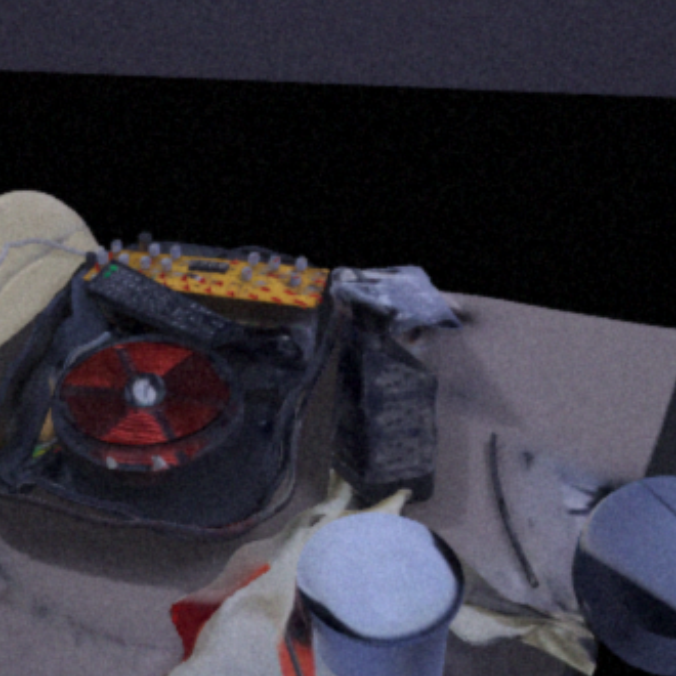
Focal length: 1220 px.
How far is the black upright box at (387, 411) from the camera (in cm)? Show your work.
True size ≈ 10.8 cm
Edges: (334, 406), (438, 416)
Apparent size = √((438 − 334)² + (416 − 406)²) = 104 px
Distance from the camera = focal length × true size / apparent size = 1220 × 10.8 / 104 = 126.7 cm
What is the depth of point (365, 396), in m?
1.262
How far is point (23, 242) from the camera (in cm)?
141.9
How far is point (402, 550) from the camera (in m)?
0.985
